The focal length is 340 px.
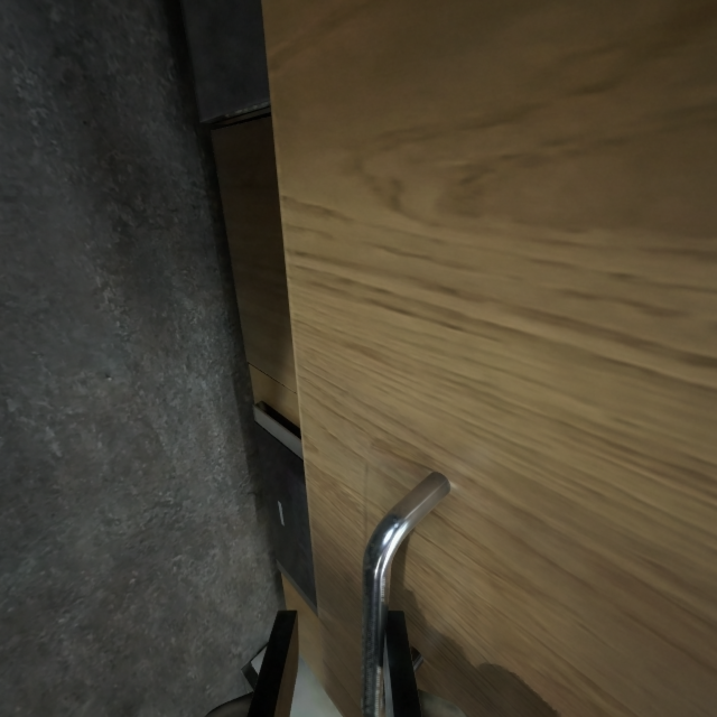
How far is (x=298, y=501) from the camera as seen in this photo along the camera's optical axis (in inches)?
30.38

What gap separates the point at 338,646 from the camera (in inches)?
8.62

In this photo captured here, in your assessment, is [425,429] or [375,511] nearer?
[425,429]

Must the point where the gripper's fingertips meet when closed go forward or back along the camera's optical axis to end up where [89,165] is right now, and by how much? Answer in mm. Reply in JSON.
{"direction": "forward", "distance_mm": 471}

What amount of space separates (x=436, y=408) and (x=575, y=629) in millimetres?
65

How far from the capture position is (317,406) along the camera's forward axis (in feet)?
0.473

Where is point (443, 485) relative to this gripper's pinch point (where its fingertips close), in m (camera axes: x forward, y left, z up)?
(-0.011, -0.031, 0.054)

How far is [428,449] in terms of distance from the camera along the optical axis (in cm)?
10.5

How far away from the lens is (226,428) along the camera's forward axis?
944mm

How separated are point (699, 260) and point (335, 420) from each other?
0.369 ft

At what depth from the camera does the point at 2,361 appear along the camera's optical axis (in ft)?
1.917

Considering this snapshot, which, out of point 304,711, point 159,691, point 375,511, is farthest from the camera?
point 304,711

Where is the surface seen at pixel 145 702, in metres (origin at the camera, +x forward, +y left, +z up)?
(1.045, 0.648, -1.046)

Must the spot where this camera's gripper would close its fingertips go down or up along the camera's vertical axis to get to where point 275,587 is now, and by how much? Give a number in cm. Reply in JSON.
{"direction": "down", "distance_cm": 79.1}

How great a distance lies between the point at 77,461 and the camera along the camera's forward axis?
2.335 ft

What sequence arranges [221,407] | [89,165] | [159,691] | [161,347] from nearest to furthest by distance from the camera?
[89,165], [161,347], [221,407], [159,691]

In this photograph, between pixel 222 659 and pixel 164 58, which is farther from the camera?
pixel 222 659

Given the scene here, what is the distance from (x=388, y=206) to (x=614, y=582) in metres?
0.102

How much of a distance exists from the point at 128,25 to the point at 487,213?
82.1 cm

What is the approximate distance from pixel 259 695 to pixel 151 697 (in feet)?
4.909

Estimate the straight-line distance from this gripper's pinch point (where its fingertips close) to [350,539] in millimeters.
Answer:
49

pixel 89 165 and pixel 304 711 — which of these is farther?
pixel 304 711

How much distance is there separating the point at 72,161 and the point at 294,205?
696mm

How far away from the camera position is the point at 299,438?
27.09 inches

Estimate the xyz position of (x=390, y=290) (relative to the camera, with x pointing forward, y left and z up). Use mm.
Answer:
(96, -9, 19)

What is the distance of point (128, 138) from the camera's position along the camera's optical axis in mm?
609

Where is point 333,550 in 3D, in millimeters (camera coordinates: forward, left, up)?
(179, 13, -100)
